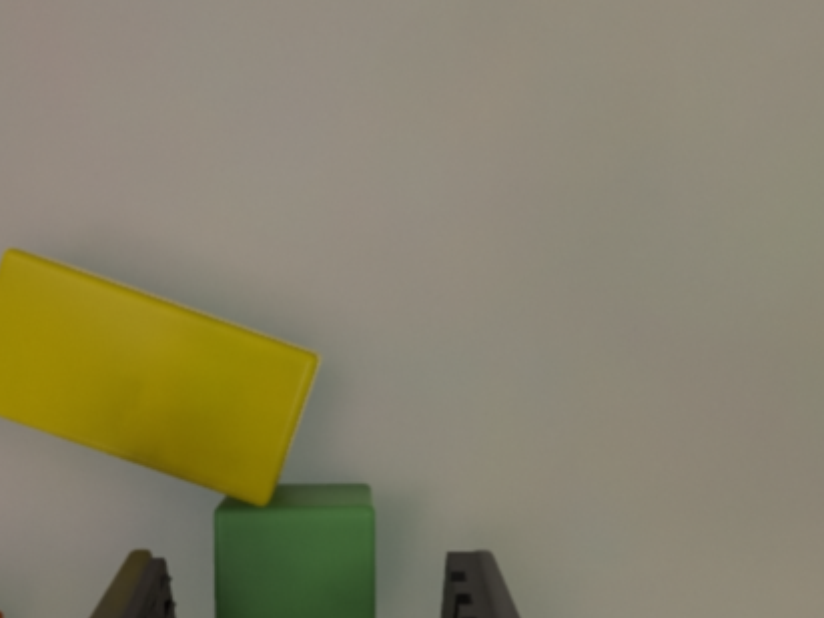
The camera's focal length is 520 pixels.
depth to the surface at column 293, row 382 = 9.1 cm
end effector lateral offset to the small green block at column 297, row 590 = 0.3 cm to the left
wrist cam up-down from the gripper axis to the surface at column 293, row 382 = 3.2 cm up
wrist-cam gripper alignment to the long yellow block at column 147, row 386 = 2.9 cm to the left, 3.1 cm up
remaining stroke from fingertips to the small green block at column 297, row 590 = 0.6 cm
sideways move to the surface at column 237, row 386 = 1.3 cm to the left
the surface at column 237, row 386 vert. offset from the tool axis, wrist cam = 3.1 cm up
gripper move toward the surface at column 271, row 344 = 0.8 cm to the left, 3.8 cm up, 2.1 cm forward
